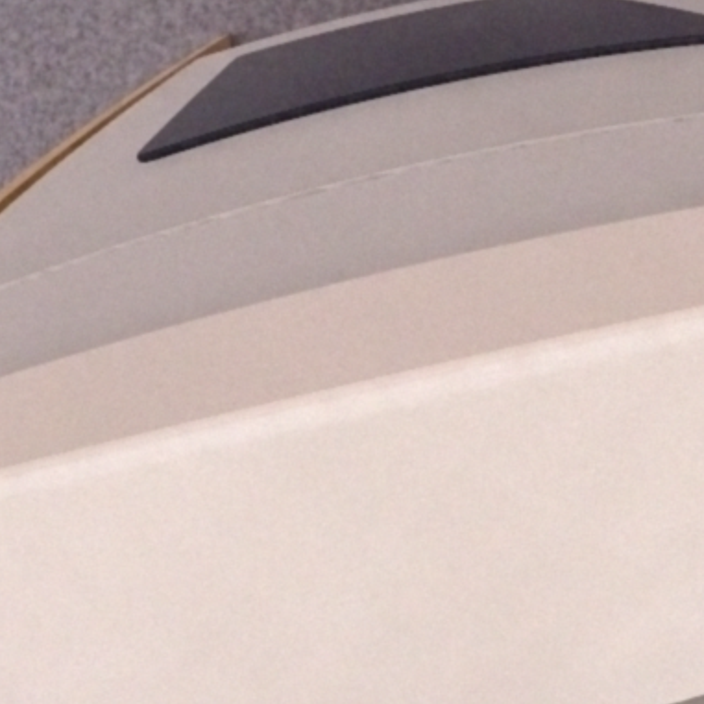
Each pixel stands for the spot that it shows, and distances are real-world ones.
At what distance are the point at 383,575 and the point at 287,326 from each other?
20 millimetres

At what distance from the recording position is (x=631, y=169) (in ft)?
0.28

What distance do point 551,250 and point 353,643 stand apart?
0.116 ft

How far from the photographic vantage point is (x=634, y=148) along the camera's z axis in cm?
9.3

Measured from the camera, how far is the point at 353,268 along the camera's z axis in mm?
79

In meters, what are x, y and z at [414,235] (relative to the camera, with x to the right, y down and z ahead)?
(0.007, -0.013, 0.083)

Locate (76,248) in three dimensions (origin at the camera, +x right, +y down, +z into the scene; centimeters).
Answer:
(-4.7, -1.8, 11.9)

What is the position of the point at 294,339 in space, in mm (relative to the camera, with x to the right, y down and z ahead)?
(-4, -1, 53)

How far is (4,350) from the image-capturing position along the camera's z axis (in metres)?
0.09

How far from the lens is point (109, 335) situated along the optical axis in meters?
0.08

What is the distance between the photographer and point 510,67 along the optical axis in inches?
6.14

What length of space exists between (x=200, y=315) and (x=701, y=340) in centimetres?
5.3

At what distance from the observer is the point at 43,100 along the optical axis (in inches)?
24.90

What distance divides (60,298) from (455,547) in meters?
0.07

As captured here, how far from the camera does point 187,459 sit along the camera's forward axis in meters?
0.05

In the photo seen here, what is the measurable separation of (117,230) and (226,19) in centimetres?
56.4

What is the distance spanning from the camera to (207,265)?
0.09 m

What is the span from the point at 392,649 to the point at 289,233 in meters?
0.06
